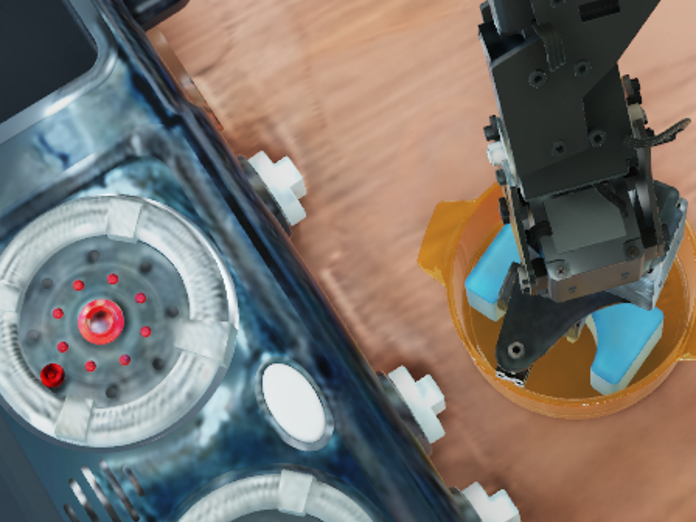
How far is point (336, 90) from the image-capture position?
3.215ft

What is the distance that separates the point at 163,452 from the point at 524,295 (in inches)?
5.49

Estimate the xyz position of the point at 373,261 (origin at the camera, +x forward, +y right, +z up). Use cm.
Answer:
(96.3, 0.9, 0.0)

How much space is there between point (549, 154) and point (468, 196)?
0.716 ft

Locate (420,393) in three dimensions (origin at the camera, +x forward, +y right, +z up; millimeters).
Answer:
(917, 25, -46)

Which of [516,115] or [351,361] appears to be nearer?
[516,115]

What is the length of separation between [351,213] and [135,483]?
132 mm

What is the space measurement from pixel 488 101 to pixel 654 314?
0.361ft

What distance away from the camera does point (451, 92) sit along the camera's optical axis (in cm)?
97.6

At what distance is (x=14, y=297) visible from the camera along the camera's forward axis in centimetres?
92.0

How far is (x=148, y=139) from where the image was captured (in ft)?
3.075

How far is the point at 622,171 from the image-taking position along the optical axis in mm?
757

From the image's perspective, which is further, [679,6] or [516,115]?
[679,6]

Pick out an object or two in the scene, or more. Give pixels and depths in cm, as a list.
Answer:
- white stove button (289, 389): 90.8 cm
- stove knob (508, 521): 90.6 cm

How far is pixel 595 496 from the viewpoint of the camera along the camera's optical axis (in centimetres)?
93.5

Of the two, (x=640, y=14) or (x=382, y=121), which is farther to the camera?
(x=382, y=121)

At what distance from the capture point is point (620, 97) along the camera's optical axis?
0.745m

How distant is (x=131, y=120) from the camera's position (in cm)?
93.9
